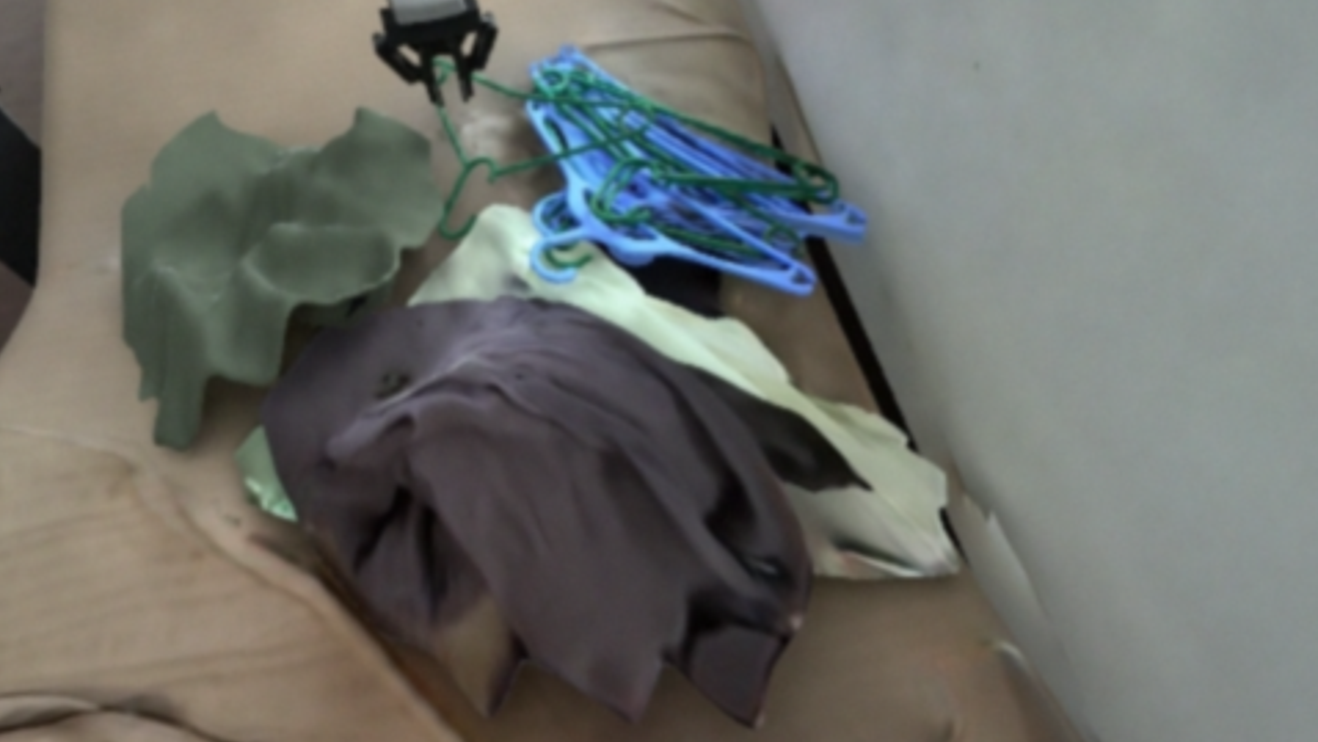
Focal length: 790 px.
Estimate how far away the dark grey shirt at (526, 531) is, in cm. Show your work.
Physical span ≈ 32.5 cm
Edges: (455, 678), (625, 331)
Span in pixels = √((625 - 455)² + (678 - 331)²) = 386 px
Distance = focal length · physical span / span in pixels = 790 · 32.5 / 386 = 66.5 cm
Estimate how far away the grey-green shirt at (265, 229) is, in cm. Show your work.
Physical span ≈ 37.8 cm
Edges: (121, 336), (407, 124)
Span in pixels = √((407 - 121)² + (336 - 124)²) = 356 px
Distance = focal length · physical span / span in pixels = 790 · 37.8 / 356 = 83.9 cm
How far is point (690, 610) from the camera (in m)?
0.622
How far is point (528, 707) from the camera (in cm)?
66.2
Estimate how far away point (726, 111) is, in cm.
100.4
